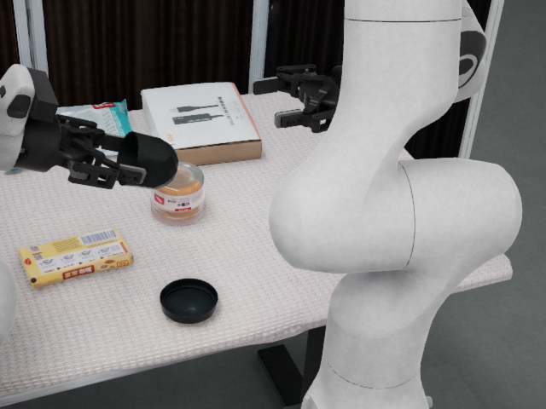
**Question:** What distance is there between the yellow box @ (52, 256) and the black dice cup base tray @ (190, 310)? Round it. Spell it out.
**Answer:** twenty-two centimetres

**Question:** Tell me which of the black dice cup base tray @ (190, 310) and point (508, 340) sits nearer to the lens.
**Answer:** the black dice cup base tray @ (190, 310)

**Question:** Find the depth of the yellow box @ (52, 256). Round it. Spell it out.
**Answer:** one hundred thirty-two centimetres

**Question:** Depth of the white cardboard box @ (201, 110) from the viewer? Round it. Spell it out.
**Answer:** one hundred sixty-four centimetres

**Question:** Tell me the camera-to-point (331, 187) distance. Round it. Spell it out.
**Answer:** eighty-five centimetres

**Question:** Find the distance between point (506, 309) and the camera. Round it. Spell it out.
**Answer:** two hundred thirty-five centimetres

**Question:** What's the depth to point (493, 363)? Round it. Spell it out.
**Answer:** two hundred nineteen centimetres

